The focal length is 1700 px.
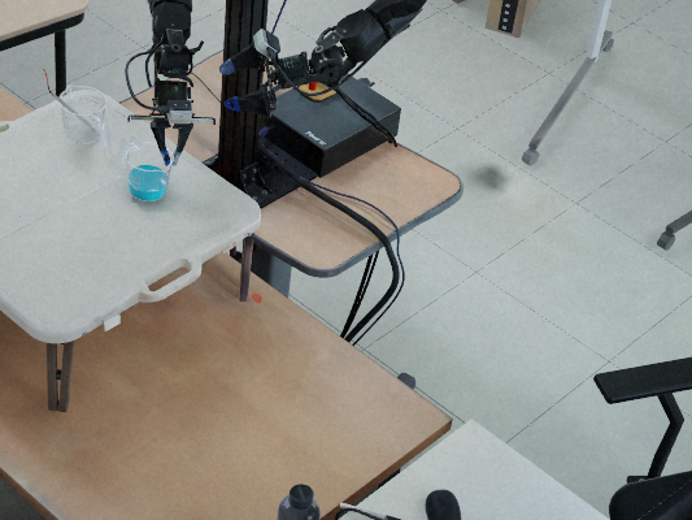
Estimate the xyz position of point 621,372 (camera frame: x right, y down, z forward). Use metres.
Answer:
(0.575, 0.235, 3.549)

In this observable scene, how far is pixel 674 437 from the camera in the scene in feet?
11.839

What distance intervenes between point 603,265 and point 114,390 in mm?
1948

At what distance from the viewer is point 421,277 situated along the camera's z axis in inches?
182.27

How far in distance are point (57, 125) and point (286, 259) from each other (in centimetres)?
53.9

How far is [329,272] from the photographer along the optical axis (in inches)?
137.02

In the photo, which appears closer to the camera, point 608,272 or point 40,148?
point 40,148

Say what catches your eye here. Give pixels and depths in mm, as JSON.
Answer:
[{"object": "beaker", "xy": [155, 176], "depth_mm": 3207}]

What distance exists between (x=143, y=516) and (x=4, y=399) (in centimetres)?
37.9

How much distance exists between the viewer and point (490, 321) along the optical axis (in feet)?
14.846

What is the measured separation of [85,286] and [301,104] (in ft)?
2.905

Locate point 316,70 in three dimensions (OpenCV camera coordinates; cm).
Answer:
(-5.5, -34.6, 310.8)

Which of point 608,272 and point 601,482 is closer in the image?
point 601,482

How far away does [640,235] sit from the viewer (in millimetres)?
4855

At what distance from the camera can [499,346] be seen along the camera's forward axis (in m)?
4.458

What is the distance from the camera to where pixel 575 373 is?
4410mm

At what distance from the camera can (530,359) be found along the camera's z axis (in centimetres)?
443.3

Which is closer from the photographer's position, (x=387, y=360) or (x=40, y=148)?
(x=40, y=148)
